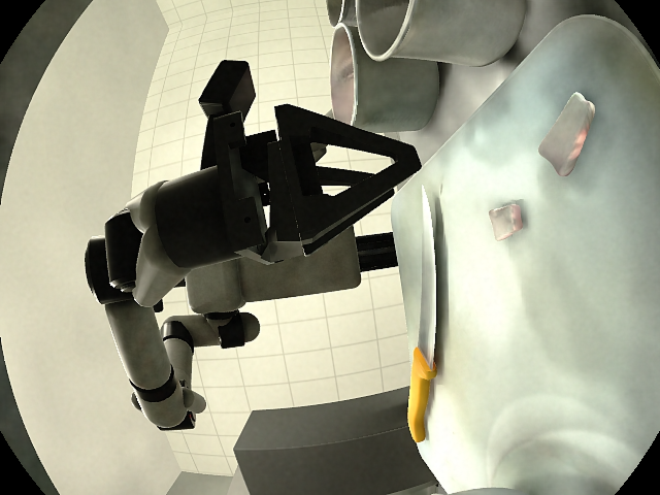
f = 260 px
Can you tell how far the knife seen at x=421, y=395 is from the camera?
[a] 10.3 in [b] 17.6 in [c] 3.5 in [d] 6.0 in
a

What's the spatial distance between the knife seen at x=421, y=395 and the point at x=606, y=287?
[a] 18.3 in [b] 9.9 in [c] 62.9 in [d] 34.0 in
b

Please identify which of the point at x=223, y=315 and the point at x=361, y=2 is nearest the camera.
[a] the point at x=223, y=315 [b] the point at x=361, y=2
b

Check which of the point at x=583, y=189 and the point at x=267, y=463 is farther from the camera.
[a] the point at x=267, y=463 [b] the point at x=583, y=189
a

Give me the range from the camera to the point at x=487, y=326.
[a] 1.5 in [b] 13.3 in [c] 6.4 in [d] 3.1 in
c

Let me know the depth of the point at x=328, y=203.
[a] 2.2 in [b] 4.3 in [c] 8.3 in
b

1 in — is the point at x=606, y=287 closer than that to the camera?
[a] Yes [b] No
b

